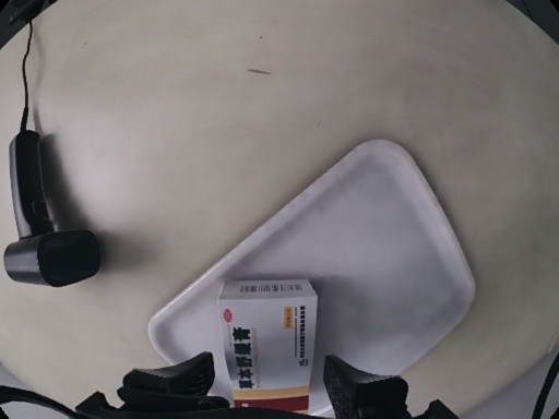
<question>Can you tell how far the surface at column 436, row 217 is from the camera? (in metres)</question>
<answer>0.154 m</answer>
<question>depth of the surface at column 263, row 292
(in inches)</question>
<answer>5.4 in</answer>
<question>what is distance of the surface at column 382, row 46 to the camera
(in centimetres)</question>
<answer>15.0 cm</answer>
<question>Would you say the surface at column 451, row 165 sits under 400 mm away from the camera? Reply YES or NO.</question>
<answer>YES</answer>
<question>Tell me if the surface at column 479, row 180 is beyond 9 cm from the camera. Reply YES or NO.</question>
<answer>YES</answer>
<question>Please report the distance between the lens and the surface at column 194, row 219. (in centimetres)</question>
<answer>16.2 cm</answer>
